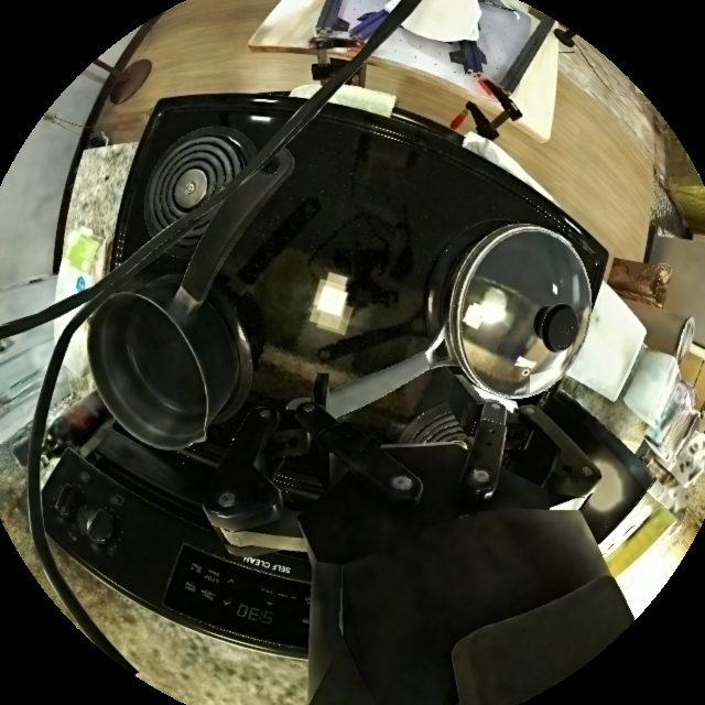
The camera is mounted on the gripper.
**Report the depth value at the black pot near <170, 403>. Report lengths in centimetres. Tell me briefly.**
35.1 cm.

**Which is further into the scene, the cookware near <533, 326> or pixel <410, 80>? Tell me briefly.**
Pixel <410, 80> is further away.

**Looking at this photo, what's the depth of the brown bag near <650, 291>? Report lengths in centimetres. Tell me briefly.**
The depth is 79.8 cm.

**Tell me the distance from the camera to pixel <219, 396>. Report lengths in centimetres. Tell me briefly.**
Looks like 28.1 cm.

**How much distance separates the camera from the stove burner coil near <195, 186>? Report lengths in centimetres. Tell me briefly.**
25.4 cm, roughly.

